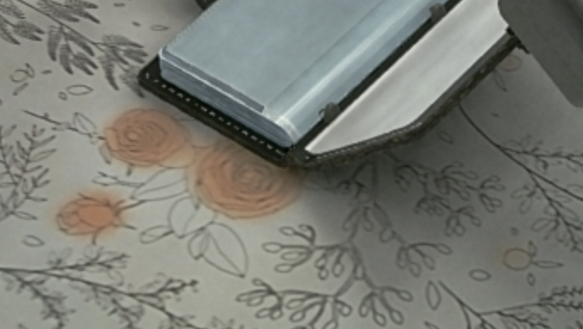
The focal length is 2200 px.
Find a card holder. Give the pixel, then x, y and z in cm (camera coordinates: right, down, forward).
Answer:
(302, 29), at (0.4, -4.7, 77.1)

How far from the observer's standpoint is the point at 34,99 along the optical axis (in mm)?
778

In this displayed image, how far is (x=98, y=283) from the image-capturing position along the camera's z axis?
71.9 cm

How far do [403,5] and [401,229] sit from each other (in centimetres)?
9.2

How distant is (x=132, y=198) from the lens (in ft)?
2.44

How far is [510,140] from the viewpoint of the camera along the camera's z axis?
0.75 m

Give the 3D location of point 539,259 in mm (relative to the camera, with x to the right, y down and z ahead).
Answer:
(80, 31, 718)

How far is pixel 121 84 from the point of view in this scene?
78.1 cm

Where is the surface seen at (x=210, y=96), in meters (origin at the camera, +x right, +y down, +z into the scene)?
(-0.028, -0.024, 0.761)

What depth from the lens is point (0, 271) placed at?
2.378ft

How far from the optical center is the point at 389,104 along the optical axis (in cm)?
73.5

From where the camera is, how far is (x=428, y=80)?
729mm
